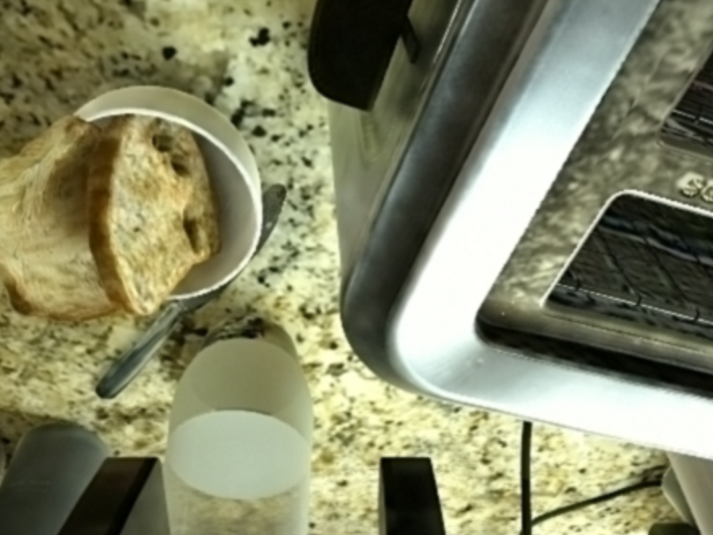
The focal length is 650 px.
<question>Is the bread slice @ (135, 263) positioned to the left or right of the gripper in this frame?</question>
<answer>left</answer>
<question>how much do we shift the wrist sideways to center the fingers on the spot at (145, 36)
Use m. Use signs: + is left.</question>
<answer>0.083</answer>
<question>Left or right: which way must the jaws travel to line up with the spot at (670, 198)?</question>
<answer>right</answer>
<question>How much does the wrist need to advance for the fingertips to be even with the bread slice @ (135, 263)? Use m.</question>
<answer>0.203</answer>
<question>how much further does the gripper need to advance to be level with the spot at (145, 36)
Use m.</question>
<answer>0.267</answer>
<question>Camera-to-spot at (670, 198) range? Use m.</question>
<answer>0.164</answer>
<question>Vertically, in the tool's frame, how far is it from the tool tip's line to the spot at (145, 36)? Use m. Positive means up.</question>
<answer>0.065</answer>
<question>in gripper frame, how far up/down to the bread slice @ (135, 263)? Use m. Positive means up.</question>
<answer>-0.030</answer>
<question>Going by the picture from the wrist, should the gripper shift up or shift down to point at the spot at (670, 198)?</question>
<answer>up</answer>
